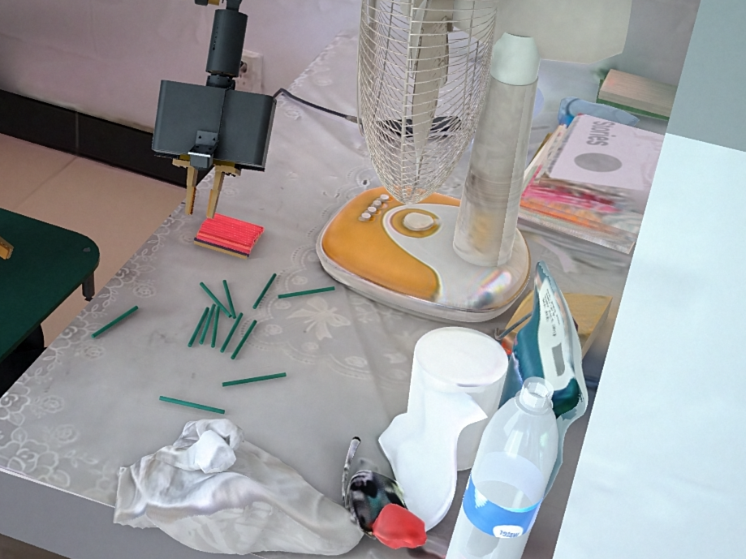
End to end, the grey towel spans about 0.224 m.
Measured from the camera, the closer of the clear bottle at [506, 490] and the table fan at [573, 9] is the clear bottle.
